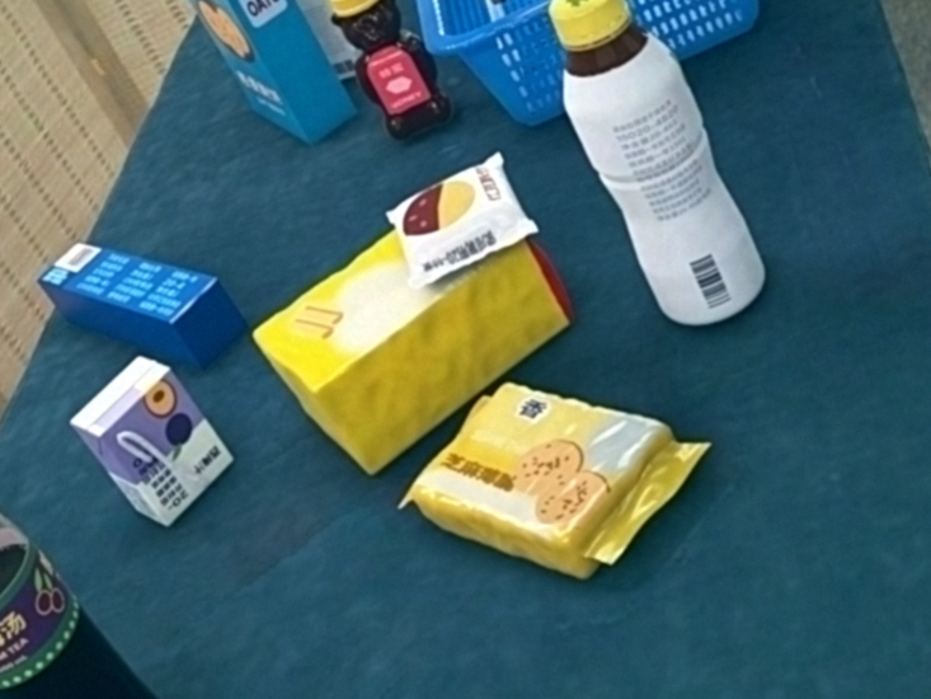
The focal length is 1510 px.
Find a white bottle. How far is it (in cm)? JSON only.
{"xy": [703, 248], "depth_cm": 85.5}
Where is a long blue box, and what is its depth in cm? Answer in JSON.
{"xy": [154, 323], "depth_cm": 110.9}
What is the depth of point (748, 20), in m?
1.127
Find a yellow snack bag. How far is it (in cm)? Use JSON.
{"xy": [586, 458], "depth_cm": 79.8}
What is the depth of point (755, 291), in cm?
88.0
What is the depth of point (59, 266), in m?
1.242
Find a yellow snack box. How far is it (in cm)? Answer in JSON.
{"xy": [370, 385], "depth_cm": 89.7}
